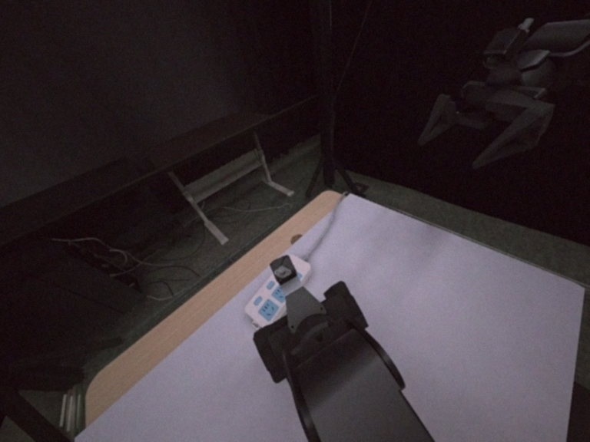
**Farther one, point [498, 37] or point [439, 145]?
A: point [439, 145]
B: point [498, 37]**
A

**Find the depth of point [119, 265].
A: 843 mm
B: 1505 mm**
B

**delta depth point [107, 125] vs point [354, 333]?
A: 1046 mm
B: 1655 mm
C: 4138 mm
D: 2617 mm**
A

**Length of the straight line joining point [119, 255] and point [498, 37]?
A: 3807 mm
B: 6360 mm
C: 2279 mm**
C

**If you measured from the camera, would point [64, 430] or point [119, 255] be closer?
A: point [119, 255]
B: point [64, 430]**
B

